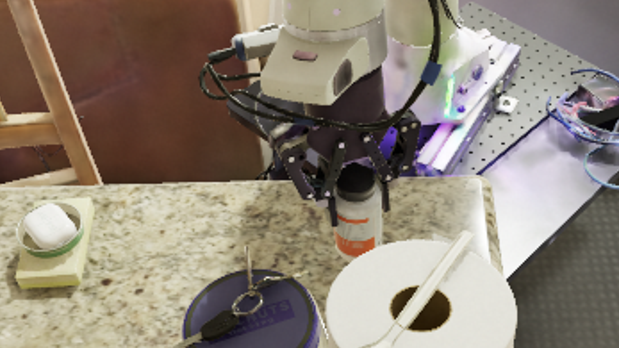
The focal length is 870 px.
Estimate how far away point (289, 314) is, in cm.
74.3
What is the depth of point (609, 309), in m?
2.128
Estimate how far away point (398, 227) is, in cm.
103.1
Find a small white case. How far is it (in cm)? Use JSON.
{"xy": [50, 231], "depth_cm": 97.2}
